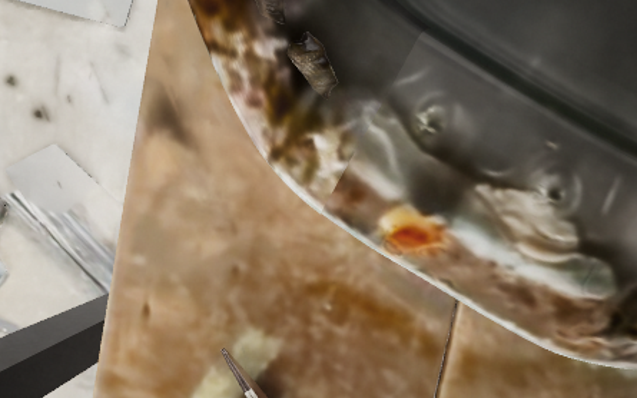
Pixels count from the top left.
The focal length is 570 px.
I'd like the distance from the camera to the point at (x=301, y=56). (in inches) 6.1 in
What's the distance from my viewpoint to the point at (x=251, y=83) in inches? 6.4 in
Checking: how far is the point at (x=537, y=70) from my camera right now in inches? 7.0 in
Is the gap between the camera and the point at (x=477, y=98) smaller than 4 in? no
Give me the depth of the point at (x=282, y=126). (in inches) 6.6 in
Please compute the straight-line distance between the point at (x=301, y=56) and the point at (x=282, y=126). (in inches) 0.9 in
